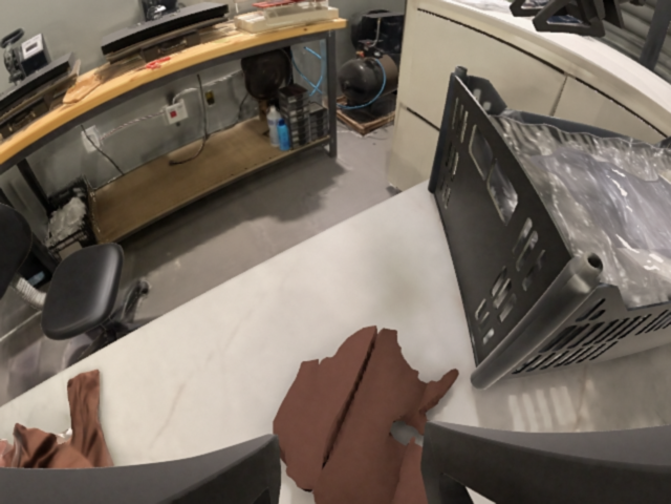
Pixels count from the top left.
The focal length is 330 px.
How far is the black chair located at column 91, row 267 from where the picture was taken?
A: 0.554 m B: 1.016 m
B
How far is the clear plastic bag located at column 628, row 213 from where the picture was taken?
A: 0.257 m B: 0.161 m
A
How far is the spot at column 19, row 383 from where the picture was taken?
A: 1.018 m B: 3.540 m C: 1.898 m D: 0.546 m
A
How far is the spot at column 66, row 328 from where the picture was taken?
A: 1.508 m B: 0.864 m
B
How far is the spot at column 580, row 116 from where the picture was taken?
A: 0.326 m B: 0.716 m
B
